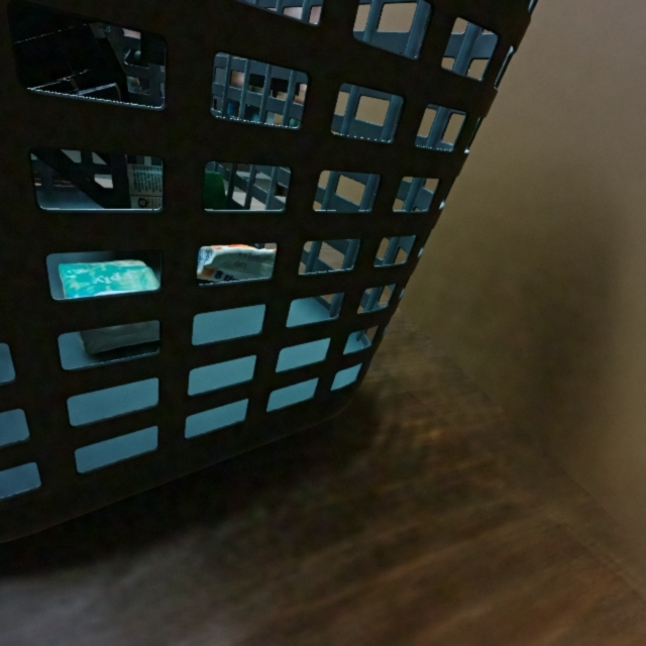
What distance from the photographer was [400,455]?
0.24 meters

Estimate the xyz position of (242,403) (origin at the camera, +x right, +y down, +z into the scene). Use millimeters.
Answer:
(-41, 41, 207)

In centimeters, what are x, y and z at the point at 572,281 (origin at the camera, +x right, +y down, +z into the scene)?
(15.2, -2.5, 24.6)

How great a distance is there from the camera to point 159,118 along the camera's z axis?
0.09 m

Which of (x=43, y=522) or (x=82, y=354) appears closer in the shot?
(x=43, y=522)

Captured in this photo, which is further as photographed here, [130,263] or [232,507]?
[130,263]

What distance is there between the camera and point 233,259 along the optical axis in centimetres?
28.7

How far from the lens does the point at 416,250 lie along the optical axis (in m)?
0.17

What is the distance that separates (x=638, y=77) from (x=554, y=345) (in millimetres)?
151

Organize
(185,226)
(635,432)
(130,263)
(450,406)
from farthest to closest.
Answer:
(450,406) → (130,263) → (635,432) → (185,226)

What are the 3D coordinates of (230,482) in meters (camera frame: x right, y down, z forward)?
(-0.045, 0.078, 0.199)

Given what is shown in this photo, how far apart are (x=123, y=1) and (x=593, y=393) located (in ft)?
0.89

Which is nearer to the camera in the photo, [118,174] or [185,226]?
[185,226]

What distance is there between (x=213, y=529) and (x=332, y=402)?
77 mm

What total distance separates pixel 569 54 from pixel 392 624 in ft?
1.04

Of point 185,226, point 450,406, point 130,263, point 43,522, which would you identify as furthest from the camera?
point 450,406

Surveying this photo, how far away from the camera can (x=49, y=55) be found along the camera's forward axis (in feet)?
0.75

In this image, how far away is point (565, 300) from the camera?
0.25m

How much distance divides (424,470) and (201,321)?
0.544 ft

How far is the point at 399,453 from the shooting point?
23.8cm

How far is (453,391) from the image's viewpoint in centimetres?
30.5

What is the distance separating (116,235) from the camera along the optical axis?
3.80 inches

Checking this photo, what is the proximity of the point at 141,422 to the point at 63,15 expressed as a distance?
0.26 metres
